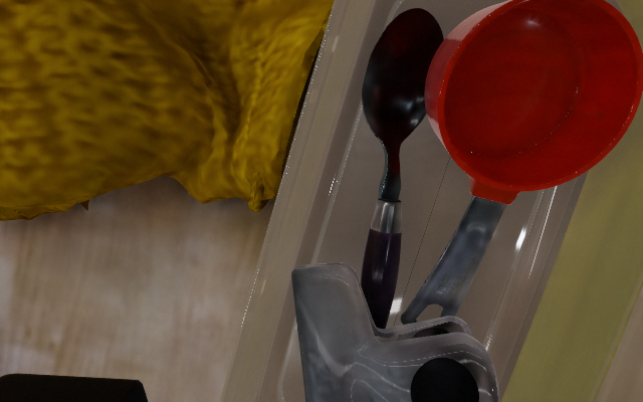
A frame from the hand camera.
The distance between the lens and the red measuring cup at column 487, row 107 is sixteen centimetres.
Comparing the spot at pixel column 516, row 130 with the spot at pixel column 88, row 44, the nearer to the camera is the spot at pixel column 88, row 44.
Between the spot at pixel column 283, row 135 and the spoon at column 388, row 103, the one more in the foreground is the spot at pixel column 283, row 135.
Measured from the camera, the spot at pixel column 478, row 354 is thirteen centimetres away.
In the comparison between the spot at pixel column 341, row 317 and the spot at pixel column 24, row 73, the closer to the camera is the spot at pixel column 24, row 73.
